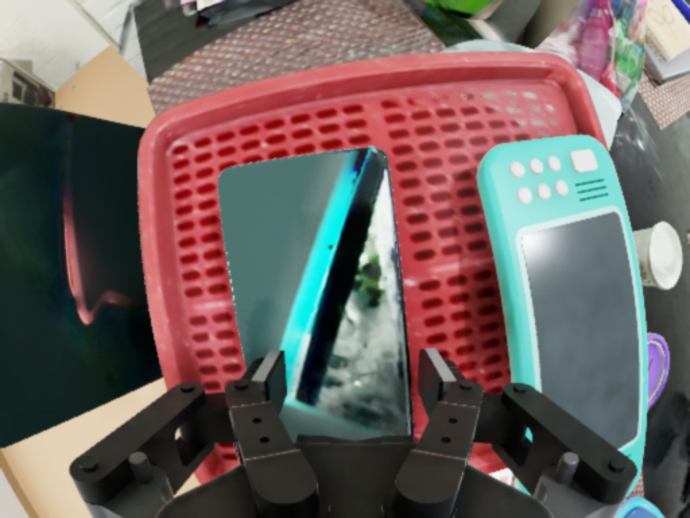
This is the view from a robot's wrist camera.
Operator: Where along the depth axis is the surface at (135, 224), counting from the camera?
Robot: 0.477 meters
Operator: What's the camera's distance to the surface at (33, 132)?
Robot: 0.311 meters
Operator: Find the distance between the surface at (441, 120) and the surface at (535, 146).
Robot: 0.054 meters
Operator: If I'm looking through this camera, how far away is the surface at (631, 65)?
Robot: 0.221 meters
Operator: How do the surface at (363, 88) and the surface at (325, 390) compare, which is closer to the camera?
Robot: the surface at (325, 390)
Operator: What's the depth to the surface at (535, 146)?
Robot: 0.142 meters
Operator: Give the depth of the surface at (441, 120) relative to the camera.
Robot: 0.170 meters
